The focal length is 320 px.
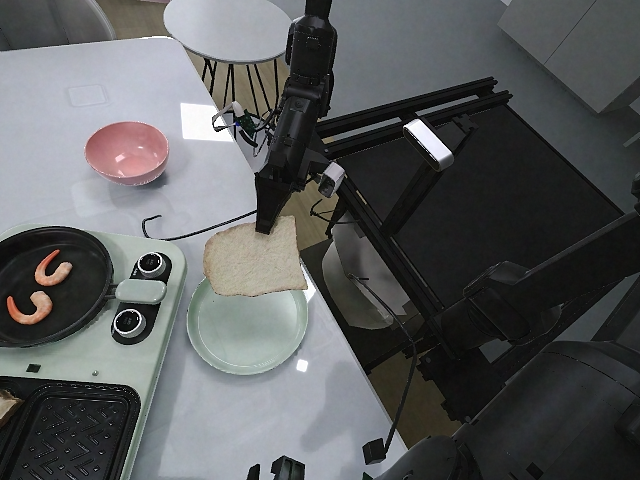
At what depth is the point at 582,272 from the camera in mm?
318

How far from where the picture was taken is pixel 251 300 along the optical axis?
20.67 inches

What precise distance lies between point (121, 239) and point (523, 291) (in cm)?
54.5

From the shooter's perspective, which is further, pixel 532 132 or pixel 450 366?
pixel 532 132

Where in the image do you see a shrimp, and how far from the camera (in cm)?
[62,273], 43.9 cm

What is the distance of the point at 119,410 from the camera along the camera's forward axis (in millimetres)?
382

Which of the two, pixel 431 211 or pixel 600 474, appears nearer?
pixel 600 474

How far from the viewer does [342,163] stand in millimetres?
802

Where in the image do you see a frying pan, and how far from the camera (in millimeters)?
(75, 309), 430 millimeters

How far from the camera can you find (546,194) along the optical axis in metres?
0.888

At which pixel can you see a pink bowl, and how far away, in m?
(129, 163), 0.604 m

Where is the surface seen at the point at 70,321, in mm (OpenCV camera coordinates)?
(-324, 106, 422)

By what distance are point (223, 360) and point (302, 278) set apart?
0.171 meters

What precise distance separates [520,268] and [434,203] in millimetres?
403

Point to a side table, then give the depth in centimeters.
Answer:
[231, 40], 111.7 centimeters

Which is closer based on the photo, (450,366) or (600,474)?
(600,474)

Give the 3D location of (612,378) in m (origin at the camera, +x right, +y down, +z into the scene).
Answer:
(0.109, 0.052, 0.121)

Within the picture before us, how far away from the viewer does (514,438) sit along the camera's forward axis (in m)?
0.121

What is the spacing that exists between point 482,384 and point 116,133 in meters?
0.790

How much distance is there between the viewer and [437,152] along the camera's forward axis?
45.5 centimetres

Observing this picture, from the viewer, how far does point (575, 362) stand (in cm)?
13.1
